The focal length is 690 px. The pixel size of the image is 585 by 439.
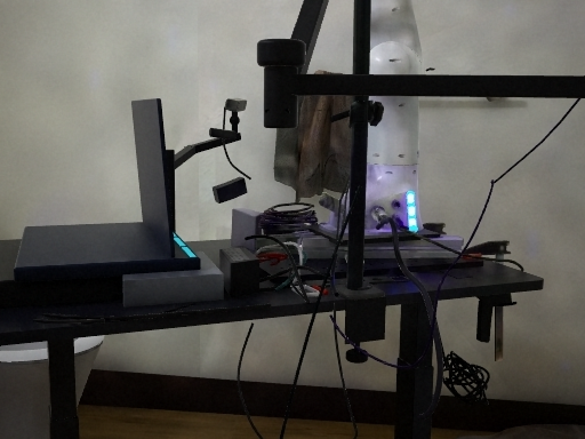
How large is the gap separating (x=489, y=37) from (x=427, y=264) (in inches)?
41.56

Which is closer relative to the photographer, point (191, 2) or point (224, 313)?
point (224, 313)

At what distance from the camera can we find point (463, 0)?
6.959 feet

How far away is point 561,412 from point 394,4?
5.086ft

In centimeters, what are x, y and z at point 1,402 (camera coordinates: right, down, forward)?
(-77.9, 49.1, 185.4)

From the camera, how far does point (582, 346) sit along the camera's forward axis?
2.243m

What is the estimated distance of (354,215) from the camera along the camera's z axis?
1.164m

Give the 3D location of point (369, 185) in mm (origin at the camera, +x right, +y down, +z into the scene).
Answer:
(159, -70, 1429)

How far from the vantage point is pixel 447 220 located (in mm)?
2231

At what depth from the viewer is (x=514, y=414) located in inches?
90.47

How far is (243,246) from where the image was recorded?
152.7cm

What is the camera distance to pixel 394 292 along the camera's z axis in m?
1.204

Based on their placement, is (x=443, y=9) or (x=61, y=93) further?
(x=61, y=93)

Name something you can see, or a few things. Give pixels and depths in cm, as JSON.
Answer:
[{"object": "cable coil", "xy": [272, 217], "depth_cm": 145.0}, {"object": "grey rectangular block", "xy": [135, 294], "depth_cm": 109.2}, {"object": "laptop", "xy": [139, 247], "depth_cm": 123.1}, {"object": "black power brick", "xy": [238, 265], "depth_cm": 115.3}]

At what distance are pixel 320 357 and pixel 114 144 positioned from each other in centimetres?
99.8

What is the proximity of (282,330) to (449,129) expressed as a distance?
86.4cm

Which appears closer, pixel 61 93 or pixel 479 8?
pixel 479 8

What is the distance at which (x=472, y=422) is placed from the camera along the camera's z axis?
231.9cm
